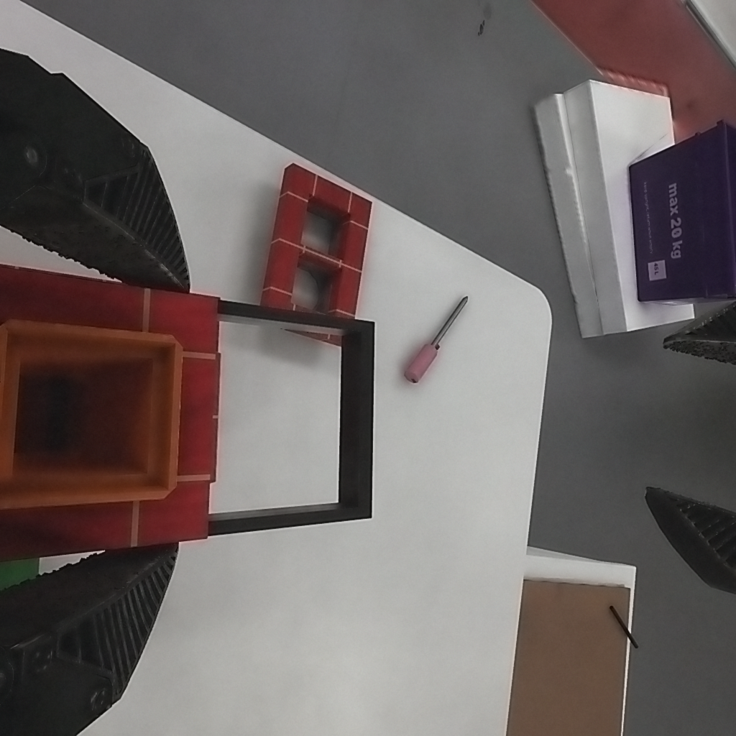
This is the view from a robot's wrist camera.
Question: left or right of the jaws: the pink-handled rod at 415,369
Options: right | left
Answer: right

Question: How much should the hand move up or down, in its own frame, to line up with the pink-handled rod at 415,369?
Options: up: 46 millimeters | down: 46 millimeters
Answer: up: 46 millimeters

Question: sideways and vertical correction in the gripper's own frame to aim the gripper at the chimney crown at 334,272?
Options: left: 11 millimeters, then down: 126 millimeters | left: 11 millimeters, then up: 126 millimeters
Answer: left: 11 millimeters, then up: 126 millimeters

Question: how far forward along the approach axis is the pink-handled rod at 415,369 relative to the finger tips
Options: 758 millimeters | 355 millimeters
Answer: 355 millimeters

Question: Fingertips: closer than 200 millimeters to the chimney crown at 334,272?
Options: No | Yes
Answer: No

